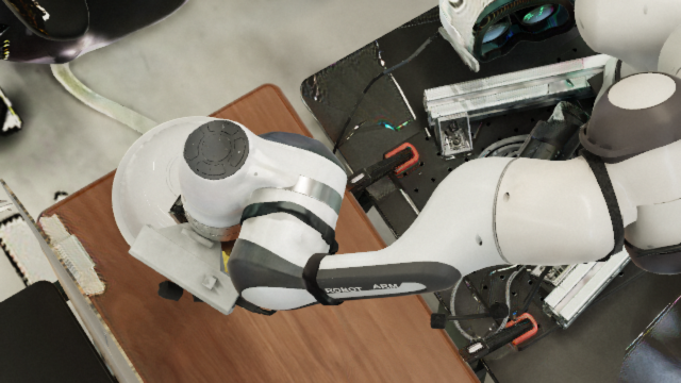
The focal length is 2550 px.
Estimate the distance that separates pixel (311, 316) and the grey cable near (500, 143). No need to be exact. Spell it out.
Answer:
Thirty-three centimetres.
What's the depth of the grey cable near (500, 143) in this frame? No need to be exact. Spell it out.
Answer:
Three hundred nineteen centimetres.
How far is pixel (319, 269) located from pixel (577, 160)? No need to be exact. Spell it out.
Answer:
Twenty-nine centimetres.
